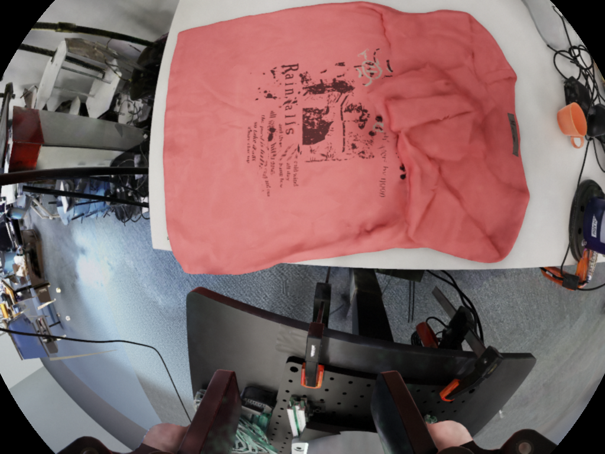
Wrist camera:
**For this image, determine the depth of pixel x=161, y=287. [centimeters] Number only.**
125.9

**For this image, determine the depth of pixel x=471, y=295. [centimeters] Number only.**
95.6

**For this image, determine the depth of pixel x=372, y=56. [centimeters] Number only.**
23.4

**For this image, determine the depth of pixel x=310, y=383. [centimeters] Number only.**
24.1

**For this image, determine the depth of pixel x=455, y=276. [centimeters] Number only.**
95.8

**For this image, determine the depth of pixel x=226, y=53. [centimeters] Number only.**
26.0

